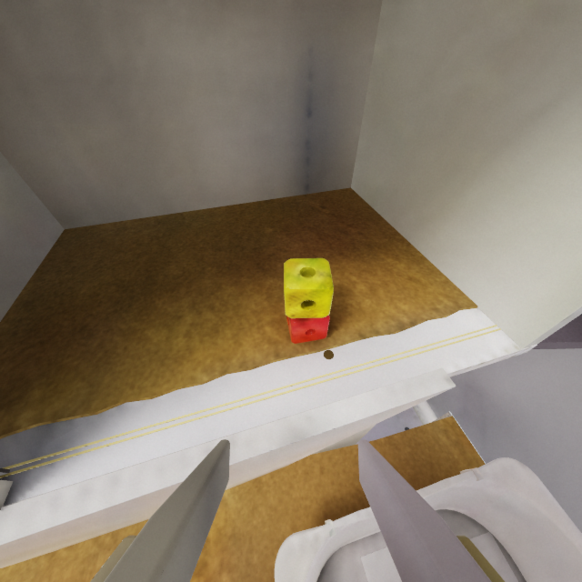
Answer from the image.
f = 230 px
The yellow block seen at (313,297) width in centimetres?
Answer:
3.6
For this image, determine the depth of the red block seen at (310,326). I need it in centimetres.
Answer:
19.8
